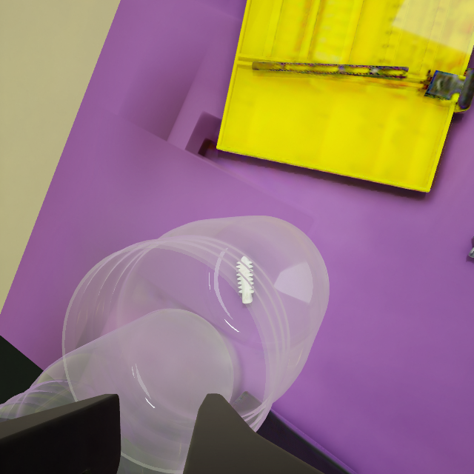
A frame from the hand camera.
| depth at point 453,101 | 8 inches |
| point 317,65 left or right of hand | right |
| range to point 469,98 from gripper tips | 9 inches |
